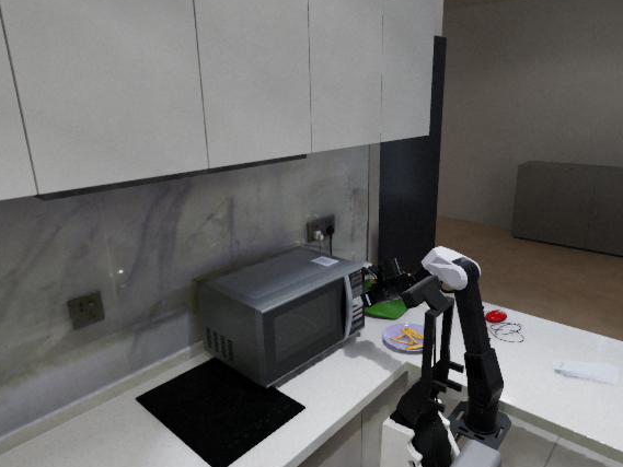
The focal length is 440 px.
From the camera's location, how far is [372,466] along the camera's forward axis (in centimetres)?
150.9

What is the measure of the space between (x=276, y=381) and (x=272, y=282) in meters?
0.308

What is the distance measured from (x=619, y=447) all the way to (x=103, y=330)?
1.441m

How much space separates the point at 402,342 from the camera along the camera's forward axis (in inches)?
63.20

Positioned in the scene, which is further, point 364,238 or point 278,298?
point 364,238

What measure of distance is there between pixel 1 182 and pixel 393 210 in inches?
107.94

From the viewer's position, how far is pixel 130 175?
96.8 centimetres

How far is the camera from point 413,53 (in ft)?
5.558

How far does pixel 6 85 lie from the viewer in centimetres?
77.8

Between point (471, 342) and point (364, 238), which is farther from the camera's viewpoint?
point (364, 238)

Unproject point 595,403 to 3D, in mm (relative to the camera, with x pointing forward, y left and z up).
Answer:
(1274, -831, -497)

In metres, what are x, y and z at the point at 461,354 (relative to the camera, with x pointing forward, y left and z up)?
(1.534, -0.525, -0.425)

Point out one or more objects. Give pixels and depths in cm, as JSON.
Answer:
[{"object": "folded papers", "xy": [590, 369], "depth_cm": 142.5}, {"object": "black induction cooktop", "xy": [207, 399], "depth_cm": 134.7}]

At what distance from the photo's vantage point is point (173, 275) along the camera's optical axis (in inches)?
57.80

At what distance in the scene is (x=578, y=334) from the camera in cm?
163.8

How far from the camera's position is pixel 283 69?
4.027 feet

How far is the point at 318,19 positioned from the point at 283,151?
404mm

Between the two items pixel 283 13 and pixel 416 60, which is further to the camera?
pixel 416 60
